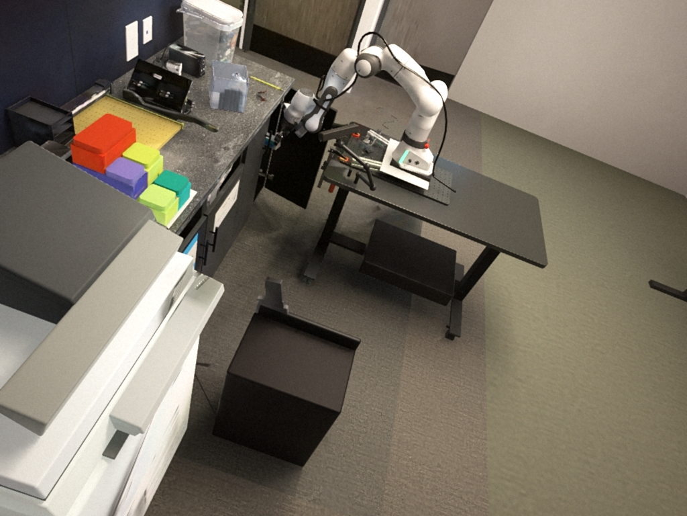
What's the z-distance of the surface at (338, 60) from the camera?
Around 2.05 m.
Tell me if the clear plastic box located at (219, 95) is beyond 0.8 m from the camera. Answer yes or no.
yes
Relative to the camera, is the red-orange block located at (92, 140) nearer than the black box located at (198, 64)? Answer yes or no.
yes
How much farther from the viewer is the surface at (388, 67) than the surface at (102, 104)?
Approximately 0.26 m.
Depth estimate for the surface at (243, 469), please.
1.86 m from the camera.
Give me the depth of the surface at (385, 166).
Around 2.21 m.
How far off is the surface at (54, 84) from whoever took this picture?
1.59 m, roughly.
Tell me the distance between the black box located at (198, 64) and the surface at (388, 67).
0.88 m or so.
